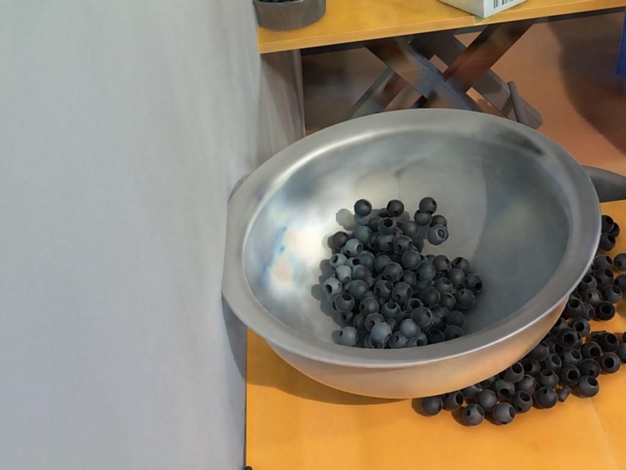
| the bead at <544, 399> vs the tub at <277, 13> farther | the tub |
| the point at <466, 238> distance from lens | 855 millimeters |
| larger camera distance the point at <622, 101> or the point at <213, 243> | the point at <622, 101> |
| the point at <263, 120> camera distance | 1208 millimeters |
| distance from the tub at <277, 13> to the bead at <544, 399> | 754 millimeters |
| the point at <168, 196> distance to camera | 549 millimeters |
